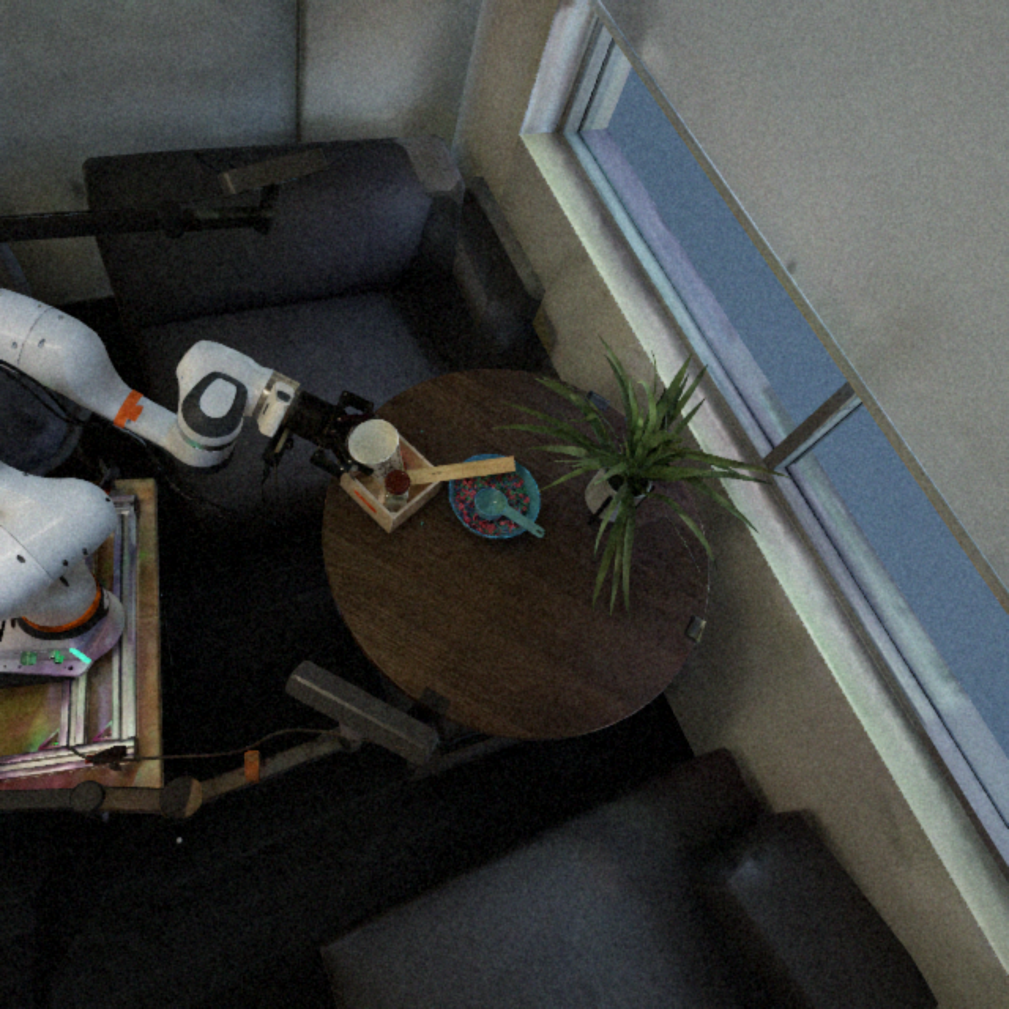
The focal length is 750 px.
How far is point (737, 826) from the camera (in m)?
1.945
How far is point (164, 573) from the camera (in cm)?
226.7
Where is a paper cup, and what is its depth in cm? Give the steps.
Position in the image: (372, 440)
Edge pixels: (363, 422), (389, 471)
Apparent size = √((389 - 363)² + (471 - 422)²) = 55 px
True size ≈ 9.6 cm
Distance from the camera = focal length × true size / apparent size = 750 × 9.6 / 55 = 130.9 cm
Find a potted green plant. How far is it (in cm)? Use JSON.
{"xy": [626, 483], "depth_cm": 136.1}
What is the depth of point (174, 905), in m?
1.911
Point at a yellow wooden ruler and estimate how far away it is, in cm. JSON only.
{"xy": [481, 469], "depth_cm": 137.0}
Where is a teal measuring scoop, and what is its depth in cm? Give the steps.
Position in the image: (494, 505)
Edge pixels: (475, 496), (545, 531)
Apparent size = √((545 - 475)² + (531 - 496)²) = 78 px
True size ≈ 14.4 cm
Distance from the camera = focal length × true size / apparent size = 750 × 14.4 / 78 = 138.5 cm
